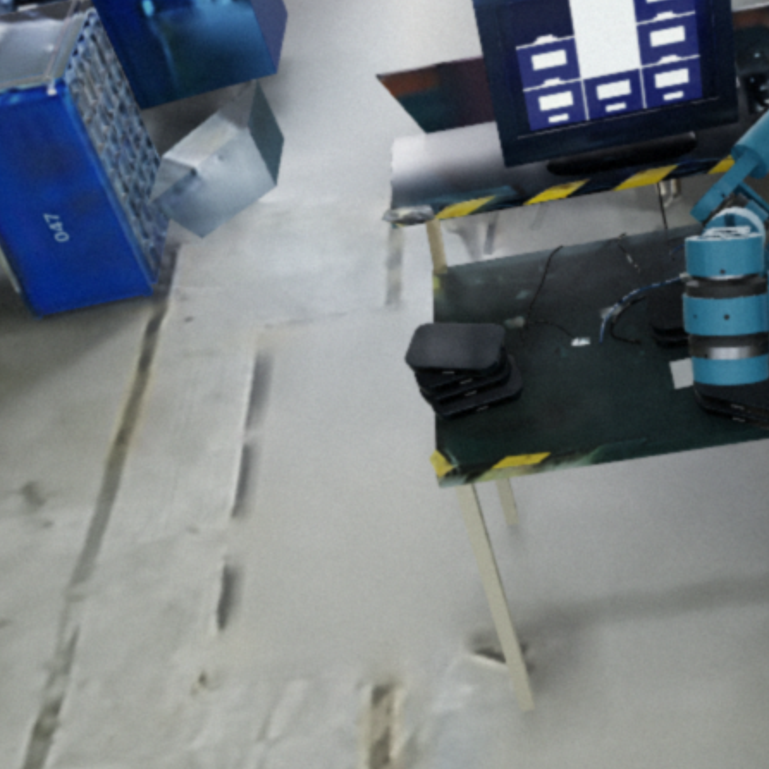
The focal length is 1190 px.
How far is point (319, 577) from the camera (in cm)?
283.4
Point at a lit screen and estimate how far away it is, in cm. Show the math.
Position in the image: (587, 86)
Edge pixels: (488, 82), (732, 33)
Size in pixels = √((732 - 488)² + (82 - 33)²) = 249 px
Real size ≈ 45.7 cm
Distance = focal length · real size / size in pixels = 1190 · 45.7 / 249 = 218.4 cm
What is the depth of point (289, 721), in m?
2.548
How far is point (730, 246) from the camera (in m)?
1.405
